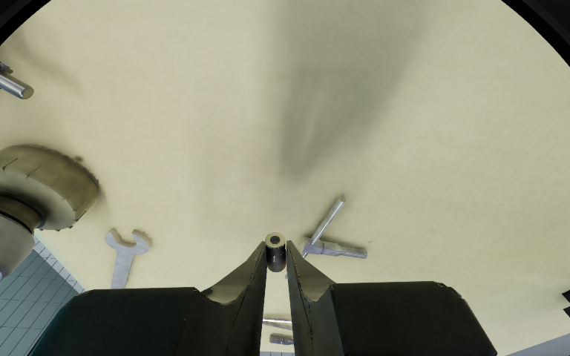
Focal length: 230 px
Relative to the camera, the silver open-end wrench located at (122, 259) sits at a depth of 231 mm.
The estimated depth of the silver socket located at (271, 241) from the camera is 136 mm.
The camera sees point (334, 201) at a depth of 183 mm.
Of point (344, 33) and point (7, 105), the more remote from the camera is point (7, 105).
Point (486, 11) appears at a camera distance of 104 mm.
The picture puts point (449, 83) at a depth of 124 mm.
